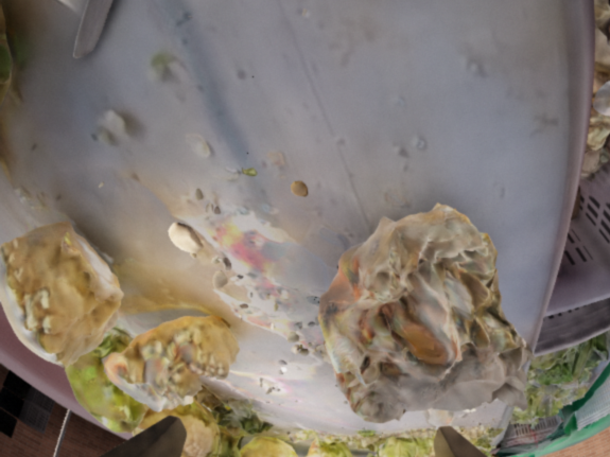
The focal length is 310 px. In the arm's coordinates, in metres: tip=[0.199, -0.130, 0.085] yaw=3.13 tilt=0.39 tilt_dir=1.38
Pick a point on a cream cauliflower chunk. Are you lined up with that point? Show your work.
Cream cauliflower chunk: pixel (40, 291)
Going straight down, the gripper lands at: (334, 206)
Gap right in the image: about -0.193 m
Gap up in the image: about -0.013 m
Image right, in the arm's axes = (cos(yaw), sin(yaw)) = (cos(3.13), sin(3.13)) = (-1.000, 0.012)
Image up, in the arm's axes = (-sin(yaw), cos(yaw)) = (-0.012, -1.000)
Move = gap right * image right + gap up * image up = -0.193 * (-1.000, 0.012) + (-0.013) * (-0.012, -1.000) = (0.193, 0.011) m
Goal = tip + move = (0.199, -0.130) + (0.193, 0.011) = (0.392, -0.119) m
Distance to move = sqrt(0.193^2 + 0.011^2) = 0.193 m
Lined up (within 0.02 m)? 0.193 >= 0.02, so no
